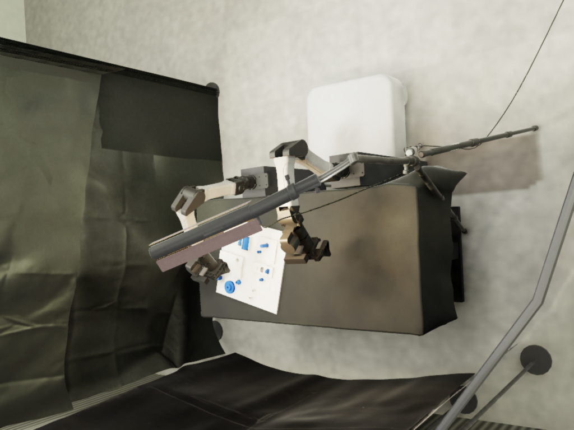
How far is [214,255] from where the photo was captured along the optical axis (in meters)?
2.84

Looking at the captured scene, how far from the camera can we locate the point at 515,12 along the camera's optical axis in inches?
105.82

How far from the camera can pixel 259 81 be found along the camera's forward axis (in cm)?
360.1

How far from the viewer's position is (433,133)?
293.8cm

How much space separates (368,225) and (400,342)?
1.02 metres

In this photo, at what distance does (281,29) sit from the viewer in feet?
11.47

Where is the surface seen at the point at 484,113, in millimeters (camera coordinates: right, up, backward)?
(964, 495, -2785)

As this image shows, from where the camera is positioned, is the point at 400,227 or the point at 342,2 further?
the point at 342,2

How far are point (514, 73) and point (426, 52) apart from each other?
1.538 feet

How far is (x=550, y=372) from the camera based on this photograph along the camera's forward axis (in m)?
2.63

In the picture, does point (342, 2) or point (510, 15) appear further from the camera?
point (342, 2)

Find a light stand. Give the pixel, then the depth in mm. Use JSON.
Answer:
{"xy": [195, 252], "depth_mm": 1856}

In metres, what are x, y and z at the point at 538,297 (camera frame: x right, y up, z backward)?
(0.454, -0.149, -1.028)

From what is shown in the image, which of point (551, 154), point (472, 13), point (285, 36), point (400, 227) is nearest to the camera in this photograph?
point (400, 227)

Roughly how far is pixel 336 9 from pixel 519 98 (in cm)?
118.2

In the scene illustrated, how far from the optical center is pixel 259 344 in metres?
3.65

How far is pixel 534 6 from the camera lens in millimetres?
2639

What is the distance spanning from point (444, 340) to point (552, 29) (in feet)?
5.20
